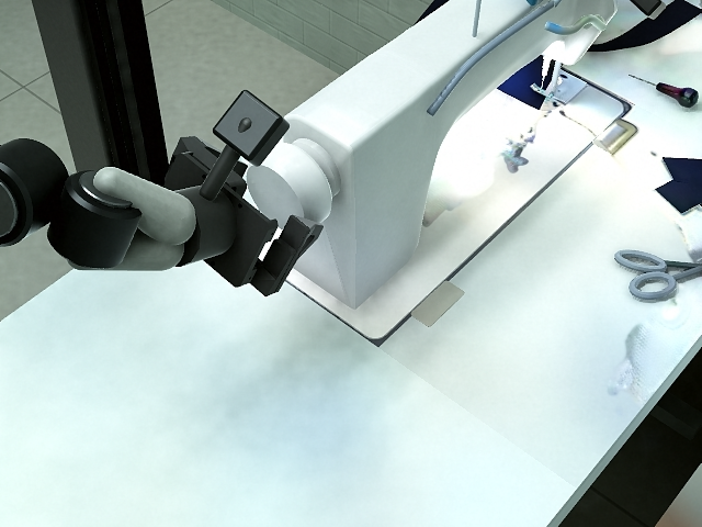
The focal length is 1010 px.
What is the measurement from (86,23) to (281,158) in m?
0.532

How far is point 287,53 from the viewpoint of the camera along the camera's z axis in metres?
2.493

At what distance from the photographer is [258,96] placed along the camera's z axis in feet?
7.831

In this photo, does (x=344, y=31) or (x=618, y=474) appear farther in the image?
(x=344, y=31)

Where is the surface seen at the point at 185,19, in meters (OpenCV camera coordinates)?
(-0.419, -0.620, 2.576)

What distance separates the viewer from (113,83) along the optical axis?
136.5 centimetres

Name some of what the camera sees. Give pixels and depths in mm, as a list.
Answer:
- scissors [658,269]: 1047 mm
- dark handled screwdriver [686,93]: 1208 mm
- white sewing machine [376,152]: 889 mm

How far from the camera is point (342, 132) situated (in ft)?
2.842

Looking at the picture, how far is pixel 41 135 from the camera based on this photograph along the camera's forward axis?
2.286 meters

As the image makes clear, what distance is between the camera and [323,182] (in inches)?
33.89

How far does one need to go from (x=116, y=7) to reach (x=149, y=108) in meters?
0.184

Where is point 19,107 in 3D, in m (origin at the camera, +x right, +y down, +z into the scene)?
(-0.768, -0.362, 2.348)

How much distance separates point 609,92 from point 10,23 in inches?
70.92

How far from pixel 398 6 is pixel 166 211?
1.539 metres

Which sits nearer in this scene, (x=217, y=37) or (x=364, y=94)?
(x=364, y=94)

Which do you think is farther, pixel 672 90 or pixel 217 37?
pixel 217 37

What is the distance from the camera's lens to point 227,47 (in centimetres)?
250.3

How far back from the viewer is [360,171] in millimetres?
884
